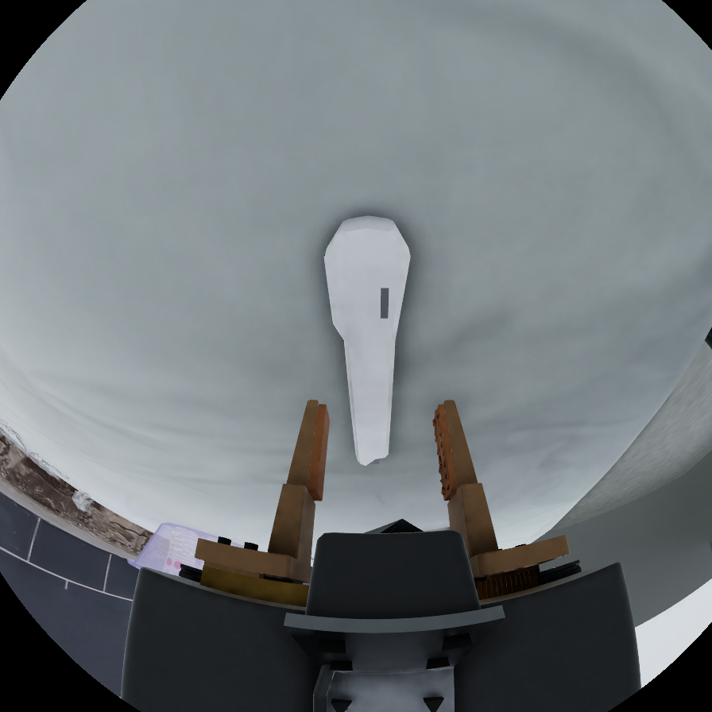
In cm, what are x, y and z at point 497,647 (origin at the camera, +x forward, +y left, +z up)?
(4.1, -2.9, -6.6)

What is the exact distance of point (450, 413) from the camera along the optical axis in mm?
107

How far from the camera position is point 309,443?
101mm

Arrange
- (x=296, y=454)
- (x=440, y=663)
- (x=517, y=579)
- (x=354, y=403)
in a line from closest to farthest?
(x=440, y=663) < (x=517, y=579) < (x=296, y=454) < (x=354, y=403)

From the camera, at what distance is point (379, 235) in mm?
72

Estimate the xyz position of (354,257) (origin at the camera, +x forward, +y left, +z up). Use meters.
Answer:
(0.077, 0.000, 0.026)

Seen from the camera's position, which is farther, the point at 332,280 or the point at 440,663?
the point at 332,280

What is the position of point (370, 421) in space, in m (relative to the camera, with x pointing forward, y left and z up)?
(0.132, -0.006, -0.029)

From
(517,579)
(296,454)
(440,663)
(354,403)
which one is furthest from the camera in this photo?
(354,403)

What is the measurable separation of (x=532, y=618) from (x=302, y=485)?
7.4cm

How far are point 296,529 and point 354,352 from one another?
59 mm

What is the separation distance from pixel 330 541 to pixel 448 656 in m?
0.031

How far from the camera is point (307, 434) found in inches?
4.10

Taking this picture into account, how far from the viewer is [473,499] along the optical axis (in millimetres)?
80

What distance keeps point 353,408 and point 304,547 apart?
0.061 m

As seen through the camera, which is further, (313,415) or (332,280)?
(313,415)

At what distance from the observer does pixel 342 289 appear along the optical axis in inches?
3.33

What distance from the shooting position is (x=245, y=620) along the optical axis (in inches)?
1.92

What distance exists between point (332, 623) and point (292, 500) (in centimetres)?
5.9

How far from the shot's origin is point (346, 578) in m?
0.035

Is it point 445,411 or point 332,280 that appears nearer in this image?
point 332,280

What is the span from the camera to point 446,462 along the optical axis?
9.5 cm
